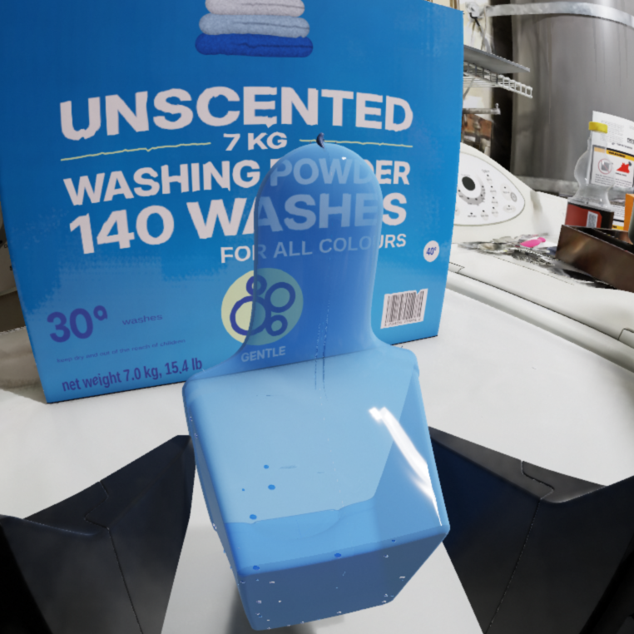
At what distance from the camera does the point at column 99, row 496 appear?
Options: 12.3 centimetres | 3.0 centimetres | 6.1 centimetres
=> 6.1 centimetres
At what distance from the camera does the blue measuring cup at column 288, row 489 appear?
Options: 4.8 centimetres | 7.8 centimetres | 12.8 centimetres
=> 7.8 centimetres
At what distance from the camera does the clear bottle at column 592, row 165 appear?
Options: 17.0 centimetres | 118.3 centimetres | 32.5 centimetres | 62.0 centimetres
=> 62.0 centimetres
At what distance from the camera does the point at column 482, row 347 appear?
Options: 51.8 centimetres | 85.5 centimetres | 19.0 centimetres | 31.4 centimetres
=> 31.4 centimetres
